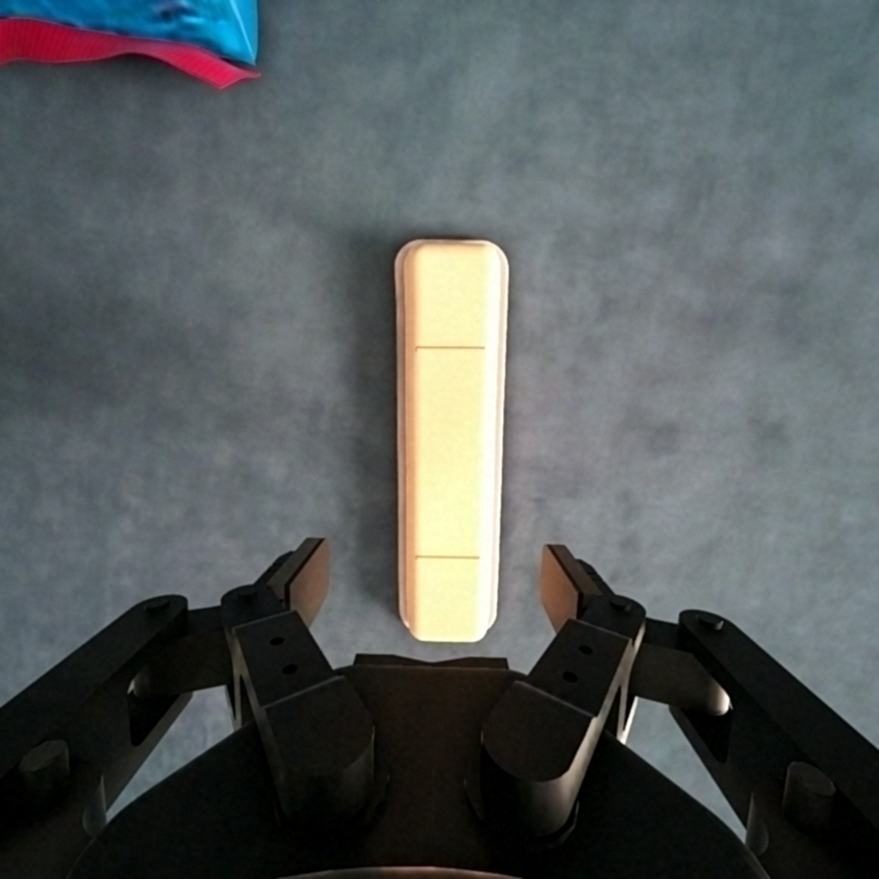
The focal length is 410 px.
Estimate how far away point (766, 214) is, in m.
0.19
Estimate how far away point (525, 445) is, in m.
0.21
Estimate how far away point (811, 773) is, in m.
0.06
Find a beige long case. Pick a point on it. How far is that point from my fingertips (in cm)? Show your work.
Where the fingertips would meet: pixel (435, 563), depth ≈ 15.0 cm
Beige long case: pixel (450, 568), depth ≈ 19.8 cm
Forward = object depth - fingertip depth = 19.8 - 15.0 = 4.8 cm
Right of the fingertips ≈ 0.7 cm
Down from the fingertips ≈ 1.7 cm
Straight-line distance = √(forward² + right² + down²) = √(4.8² + 0.7² + 1.7²) = 5.1 cm
